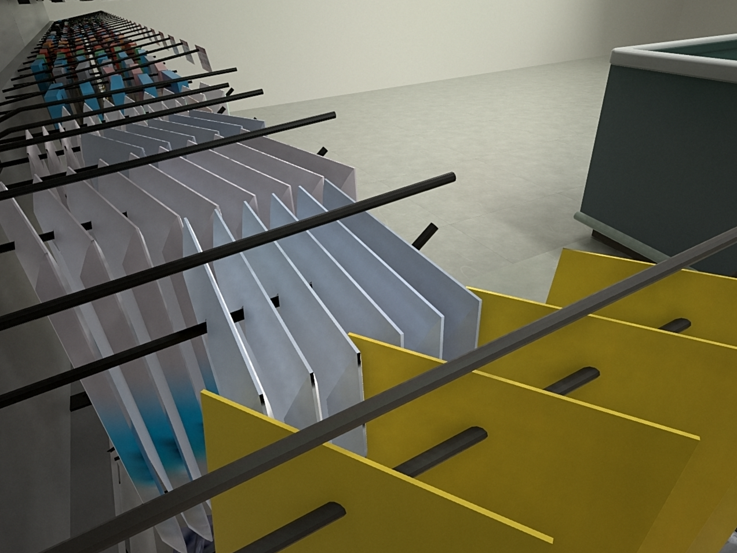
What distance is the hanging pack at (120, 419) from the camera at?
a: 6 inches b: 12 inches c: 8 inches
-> b
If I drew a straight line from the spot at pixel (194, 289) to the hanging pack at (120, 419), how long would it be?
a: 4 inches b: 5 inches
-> b
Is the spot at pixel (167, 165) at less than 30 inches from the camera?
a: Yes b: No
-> a
